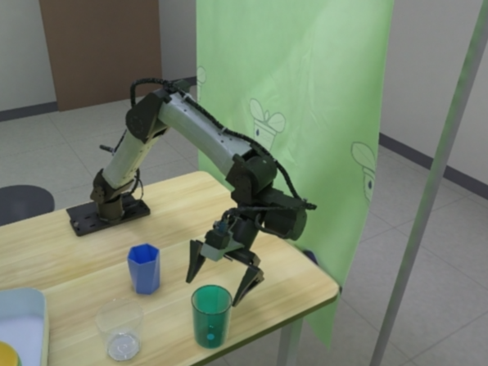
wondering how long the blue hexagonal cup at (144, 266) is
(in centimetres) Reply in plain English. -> It's 10.5 cm long.
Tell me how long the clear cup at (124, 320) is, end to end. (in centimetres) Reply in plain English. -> It's 11.2 cm long.
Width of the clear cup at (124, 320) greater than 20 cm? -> No
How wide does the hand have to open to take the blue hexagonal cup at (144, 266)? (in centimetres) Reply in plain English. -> It measures about 6.2 cm.
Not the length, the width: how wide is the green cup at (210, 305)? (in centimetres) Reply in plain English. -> I'd put it at 6.9 cm.
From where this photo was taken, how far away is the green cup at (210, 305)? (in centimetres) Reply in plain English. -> The camera is 88.5 cm from the green cup at (210, 305).
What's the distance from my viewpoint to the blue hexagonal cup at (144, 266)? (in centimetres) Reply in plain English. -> 93.0 cm.
